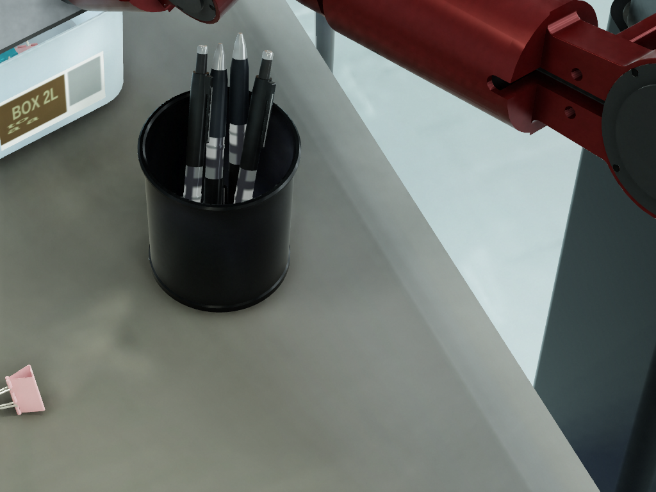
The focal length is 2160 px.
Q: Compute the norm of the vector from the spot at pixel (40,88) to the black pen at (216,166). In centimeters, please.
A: About 13.3 centimeters.
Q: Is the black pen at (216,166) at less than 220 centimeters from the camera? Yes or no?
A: Yes.
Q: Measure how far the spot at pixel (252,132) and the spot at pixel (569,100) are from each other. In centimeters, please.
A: About 29.2 centimeters.
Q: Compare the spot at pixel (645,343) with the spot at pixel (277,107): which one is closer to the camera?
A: The spot at pixel (277,107).
